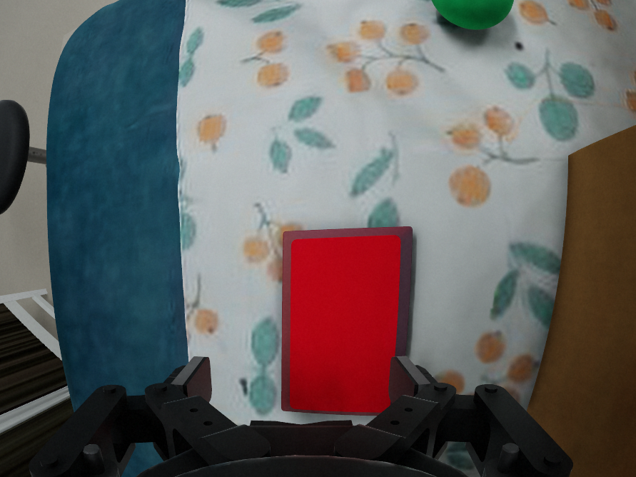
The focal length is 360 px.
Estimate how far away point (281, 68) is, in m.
0.241
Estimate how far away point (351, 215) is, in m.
0.236
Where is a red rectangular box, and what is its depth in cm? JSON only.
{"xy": [332, 373], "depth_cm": 23.0}
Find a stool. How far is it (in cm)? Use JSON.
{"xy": [8, 158], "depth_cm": 65.8}
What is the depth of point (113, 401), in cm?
10.3
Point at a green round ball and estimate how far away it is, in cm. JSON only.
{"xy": [470, 3], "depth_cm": 16.4}
